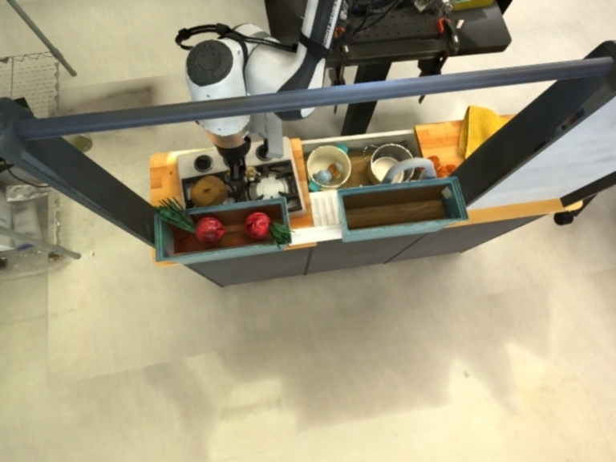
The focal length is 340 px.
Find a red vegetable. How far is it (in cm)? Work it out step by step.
Location: (212, 227)
Endpoints: (162, 205), (220, 236)
Apparent span = √((220 - 162)² + (236 - 205)²) = 66 px
Real span ≈ 12.7 cm
Depth = focal length · real span / apparent span = 340 · 12.7 / 66 = 65.4 cm
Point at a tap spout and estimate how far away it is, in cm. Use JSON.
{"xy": [394, 169], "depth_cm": 69.7}
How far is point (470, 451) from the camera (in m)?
1.256
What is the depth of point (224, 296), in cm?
136.9
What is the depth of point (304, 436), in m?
1.245
